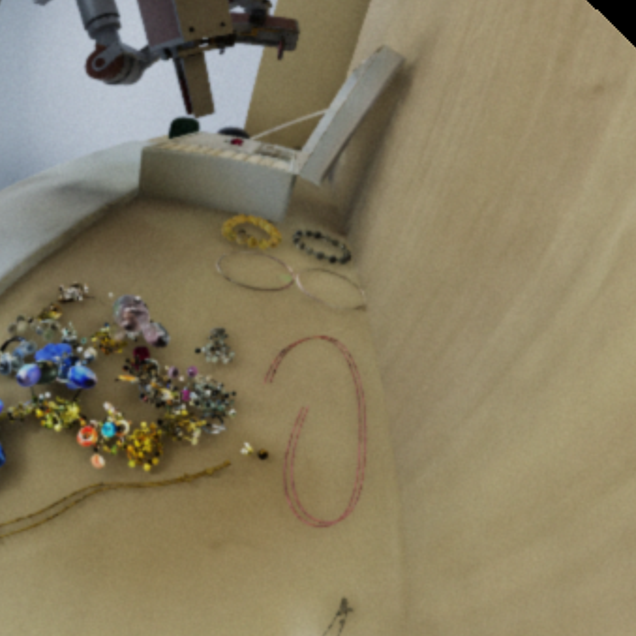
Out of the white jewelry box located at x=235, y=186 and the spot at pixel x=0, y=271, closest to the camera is the spot at pixel x=0, y=271.
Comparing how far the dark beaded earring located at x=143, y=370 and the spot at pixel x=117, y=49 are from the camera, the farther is the spot at pixel x=117, y=49.
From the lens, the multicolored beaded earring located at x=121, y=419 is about 4.5 in away.
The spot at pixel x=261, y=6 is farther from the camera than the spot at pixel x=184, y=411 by 14.5 in.
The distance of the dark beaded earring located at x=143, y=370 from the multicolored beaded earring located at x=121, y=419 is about 1.0 in.
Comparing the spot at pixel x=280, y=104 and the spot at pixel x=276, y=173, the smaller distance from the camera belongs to the spot at pixel x=276, y=173.
